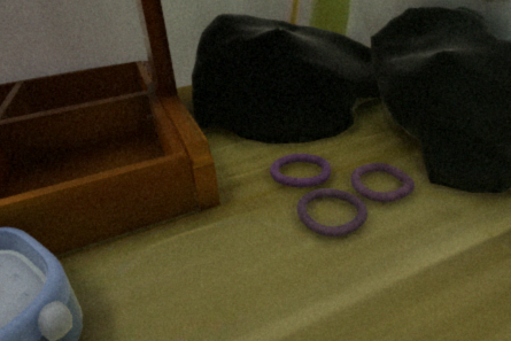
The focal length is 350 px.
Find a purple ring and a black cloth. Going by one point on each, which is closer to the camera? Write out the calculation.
Purple ring: pixel (362, 212), depth ~ 20.9 cm
Black cloth: pixel (332, 72), depth ~ 32.2 cm
Depths: 20.9 < 32.2
Closer to the camera: purple ring
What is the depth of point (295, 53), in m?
0.320
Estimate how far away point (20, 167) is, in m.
0.293
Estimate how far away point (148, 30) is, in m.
0.275
